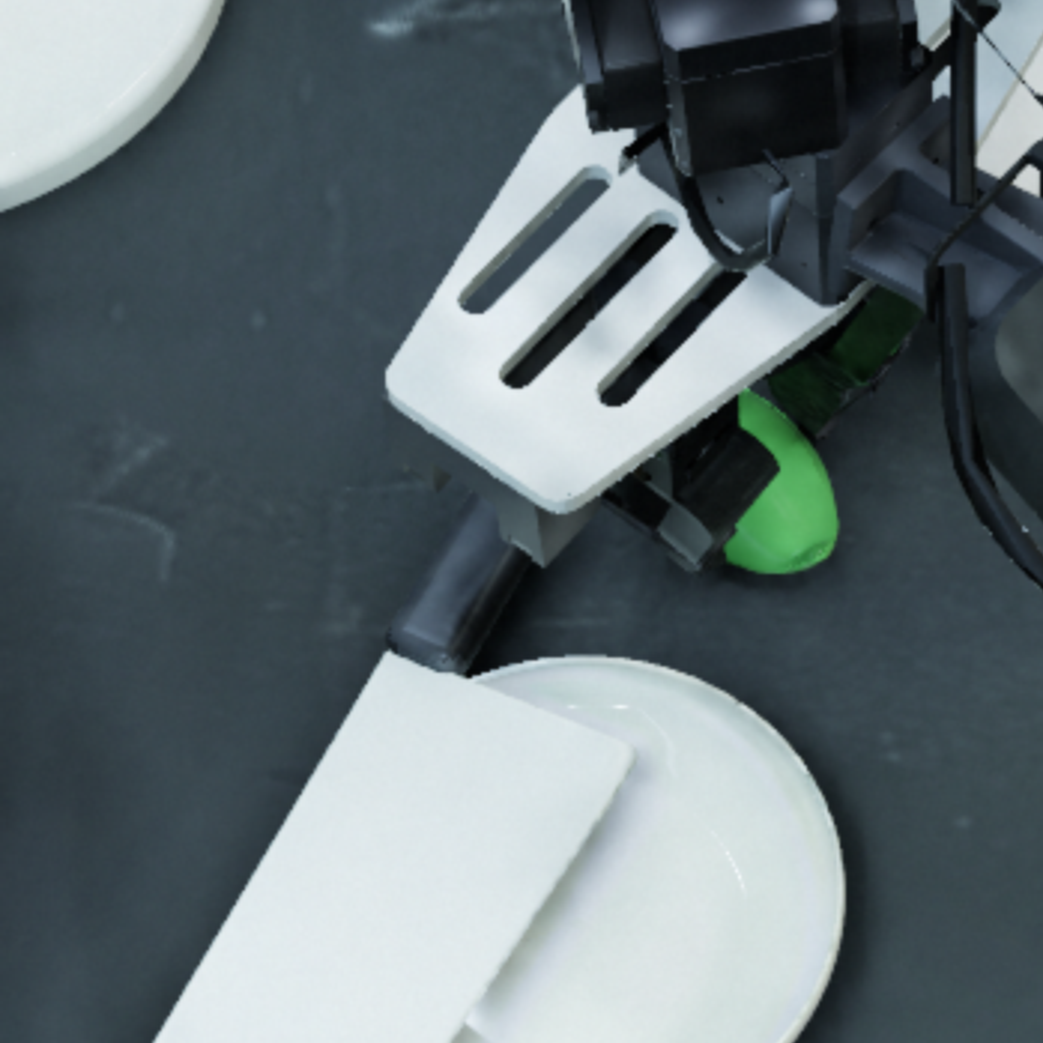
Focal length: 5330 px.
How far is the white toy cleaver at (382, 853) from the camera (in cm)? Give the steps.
True size ≈ 5.1 cm
Edge pixels: (296, 801), (522, 937)
Size in the image = sqrt((522 - 296)^2 + (937 - 801)^2) = 264 px
Distance from the camera = focal length * true size / size in the image = 5330 * 5.1 / 264 = 103.0 cm
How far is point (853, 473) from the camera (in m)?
1.039
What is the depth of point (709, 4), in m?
0.854
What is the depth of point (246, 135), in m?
1.085
